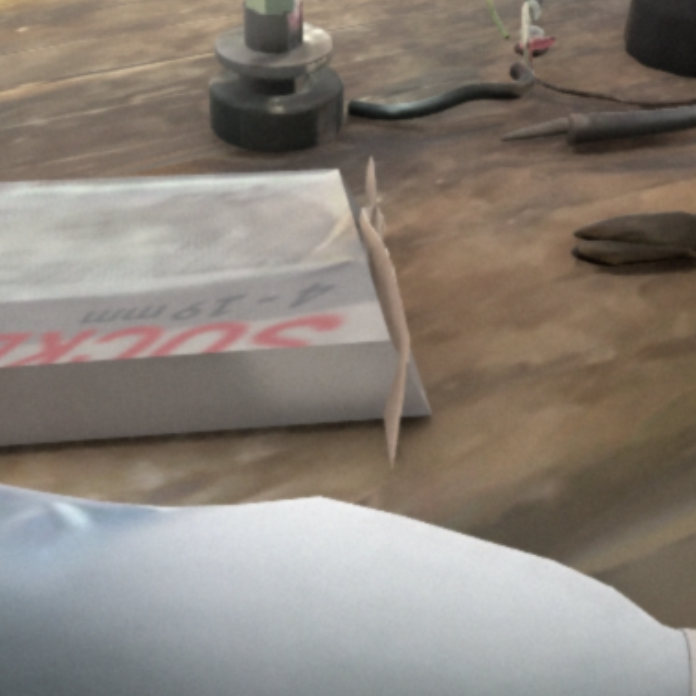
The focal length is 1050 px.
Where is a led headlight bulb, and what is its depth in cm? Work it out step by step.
Location: (261, 74)
Edge pixels: (216, 39), (332, 39)
Span in pixels = 332 - 216 = 116 px
Real span ≈ 4.7 cm
Distance = focal length · real span / span in pixels = 1050 · 4.7 / 116 = 42.5 cm
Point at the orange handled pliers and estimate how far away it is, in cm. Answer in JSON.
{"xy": [634, 243], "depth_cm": 35.7}
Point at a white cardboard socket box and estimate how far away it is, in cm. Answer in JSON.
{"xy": [103, 340], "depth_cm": 29.8}
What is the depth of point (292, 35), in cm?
41.4
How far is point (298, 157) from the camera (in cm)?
42.5
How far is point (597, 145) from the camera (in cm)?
42.4
